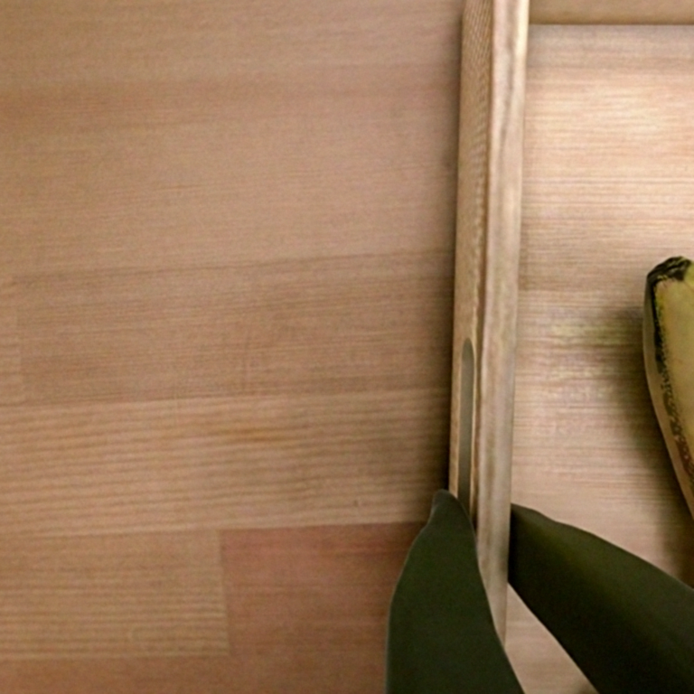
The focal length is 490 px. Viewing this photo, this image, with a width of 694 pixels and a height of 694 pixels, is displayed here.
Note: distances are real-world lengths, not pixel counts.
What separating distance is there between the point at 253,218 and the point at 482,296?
7.9 cm

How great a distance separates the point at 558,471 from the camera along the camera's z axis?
0.514ft

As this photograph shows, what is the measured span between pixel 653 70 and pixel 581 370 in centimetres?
9.2

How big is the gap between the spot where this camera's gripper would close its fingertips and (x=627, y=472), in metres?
0.053

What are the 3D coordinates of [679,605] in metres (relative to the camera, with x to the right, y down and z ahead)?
(0.055, 0.043, 0.082)

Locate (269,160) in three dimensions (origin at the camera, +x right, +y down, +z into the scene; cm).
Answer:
(-2.5, -5.9, 15.7)

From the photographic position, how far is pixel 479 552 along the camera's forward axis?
124mm

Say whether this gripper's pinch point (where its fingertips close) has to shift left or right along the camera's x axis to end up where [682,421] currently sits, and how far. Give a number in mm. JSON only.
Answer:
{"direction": "right", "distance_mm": 52}

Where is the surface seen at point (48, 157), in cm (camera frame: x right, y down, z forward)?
(-9.6, -6.1, 15.9)

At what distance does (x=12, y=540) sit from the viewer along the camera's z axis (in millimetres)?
168

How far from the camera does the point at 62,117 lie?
158 mm

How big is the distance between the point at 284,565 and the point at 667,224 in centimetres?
16.3

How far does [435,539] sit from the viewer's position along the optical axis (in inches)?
4.40

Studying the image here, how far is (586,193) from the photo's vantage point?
0.151 meters

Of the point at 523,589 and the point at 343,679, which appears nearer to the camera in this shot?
the point at 523,589

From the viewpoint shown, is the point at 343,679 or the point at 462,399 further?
the point at 343,679

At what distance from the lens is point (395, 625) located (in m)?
0.079

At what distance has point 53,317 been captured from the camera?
6.38 inches

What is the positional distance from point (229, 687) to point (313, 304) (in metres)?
0.134

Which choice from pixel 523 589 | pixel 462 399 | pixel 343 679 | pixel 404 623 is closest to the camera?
pixel 404 623

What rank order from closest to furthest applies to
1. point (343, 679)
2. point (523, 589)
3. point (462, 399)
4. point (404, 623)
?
1. point (404, 623)
2. point (523, 589)
3. point (462, 399)
4. point (343, 679)

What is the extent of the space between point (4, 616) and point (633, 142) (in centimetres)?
25.7

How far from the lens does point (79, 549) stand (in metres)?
0.167

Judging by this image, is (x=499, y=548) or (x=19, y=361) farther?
(x=19, y=361)

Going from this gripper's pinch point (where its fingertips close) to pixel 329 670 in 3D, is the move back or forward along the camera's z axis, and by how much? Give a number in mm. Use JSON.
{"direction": "forward", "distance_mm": 21}

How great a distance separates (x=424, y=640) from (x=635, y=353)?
119mm

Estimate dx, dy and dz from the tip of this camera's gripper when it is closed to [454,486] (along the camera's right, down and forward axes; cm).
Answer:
(-0.4, -0.6, 0.3)
